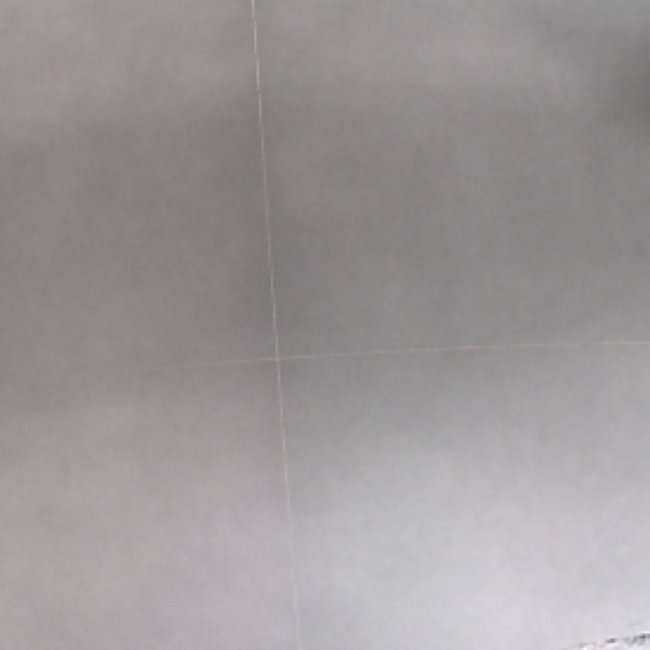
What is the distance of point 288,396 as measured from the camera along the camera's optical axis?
1.005 m

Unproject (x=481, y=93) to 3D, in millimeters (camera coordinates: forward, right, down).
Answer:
(1103, 234, -359)

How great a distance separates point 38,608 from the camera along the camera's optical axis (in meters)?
0.939

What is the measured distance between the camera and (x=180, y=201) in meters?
1.056

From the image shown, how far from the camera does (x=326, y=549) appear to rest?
3.168 ft

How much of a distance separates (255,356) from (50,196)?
39.1 centimetres

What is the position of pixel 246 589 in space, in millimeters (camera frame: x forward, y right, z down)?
(952, -105, 350)

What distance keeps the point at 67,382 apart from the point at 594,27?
0.991 m

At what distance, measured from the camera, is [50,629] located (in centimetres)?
93.3

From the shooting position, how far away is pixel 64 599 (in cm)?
94.2

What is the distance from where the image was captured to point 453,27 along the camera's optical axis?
3.694 ft

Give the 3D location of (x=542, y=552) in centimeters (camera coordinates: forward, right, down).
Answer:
(97.2, 30.3, 30.4)

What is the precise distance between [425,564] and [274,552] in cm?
20.4

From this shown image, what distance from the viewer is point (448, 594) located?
957 millimetres

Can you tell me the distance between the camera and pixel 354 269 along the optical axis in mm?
1042
